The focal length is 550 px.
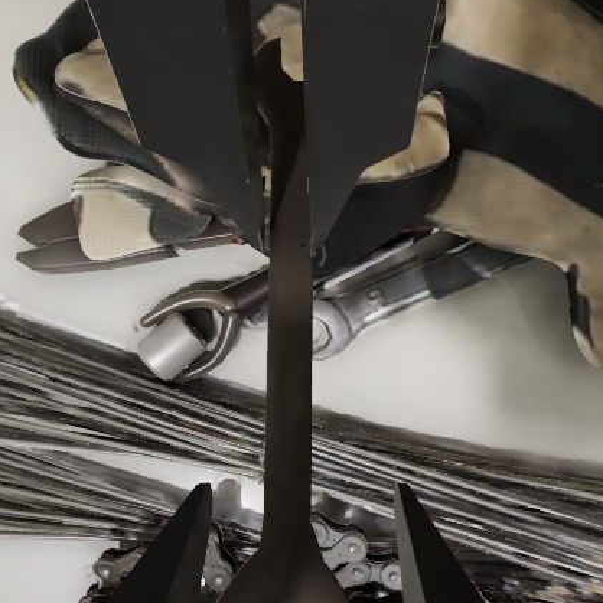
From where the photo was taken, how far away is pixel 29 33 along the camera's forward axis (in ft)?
0.70

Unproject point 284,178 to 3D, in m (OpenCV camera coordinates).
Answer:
(-0.003, -0.023, 0.103)

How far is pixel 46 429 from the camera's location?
190 millimetres

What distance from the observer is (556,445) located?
0.20 meters

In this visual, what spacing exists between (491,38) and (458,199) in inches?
2.32

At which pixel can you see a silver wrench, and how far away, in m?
(372, 307), 0.202 m

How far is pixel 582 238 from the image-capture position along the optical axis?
0.17 meters

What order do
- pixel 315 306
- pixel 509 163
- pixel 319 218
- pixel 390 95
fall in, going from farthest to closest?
pixel 315 306 > pixel 509 163 > pixel 319 218 > pixel 390 95

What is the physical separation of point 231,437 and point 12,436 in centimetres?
7.6

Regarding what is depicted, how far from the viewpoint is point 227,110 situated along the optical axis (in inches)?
2.45

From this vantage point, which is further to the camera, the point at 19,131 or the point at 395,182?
the point at 19,131

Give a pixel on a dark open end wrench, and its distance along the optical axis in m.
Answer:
[269, 583], 0.086 m

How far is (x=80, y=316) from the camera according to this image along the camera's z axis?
8.31 inches

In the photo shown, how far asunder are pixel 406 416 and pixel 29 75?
0.548 feet

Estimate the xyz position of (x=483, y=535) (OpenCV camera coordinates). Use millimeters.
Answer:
(62, 79, 179)

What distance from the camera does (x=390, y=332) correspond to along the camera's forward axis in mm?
207

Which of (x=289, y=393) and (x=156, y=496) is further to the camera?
(x=156, y=496)

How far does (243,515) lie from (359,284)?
99mm

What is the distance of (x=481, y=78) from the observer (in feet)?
0.61
